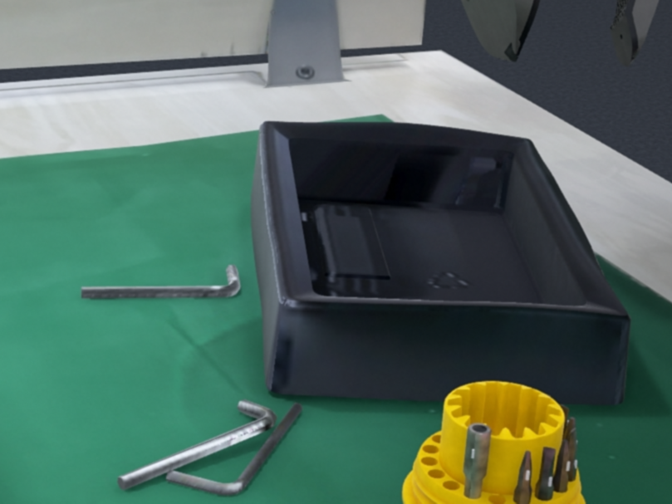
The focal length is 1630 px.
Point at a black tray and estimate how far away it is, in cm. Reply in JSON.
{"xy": [454, 303], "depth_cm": 53.5}
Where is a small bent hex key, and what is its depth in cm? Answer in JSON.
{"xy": [291, 417], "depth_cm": 52.2}
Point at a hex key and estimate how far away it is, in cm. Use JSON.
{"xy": [201, 293], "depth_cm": 60.7}
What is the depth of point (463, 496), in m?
0.412
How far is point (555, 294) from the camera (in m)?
0.599
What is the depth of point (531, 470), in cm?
40.8
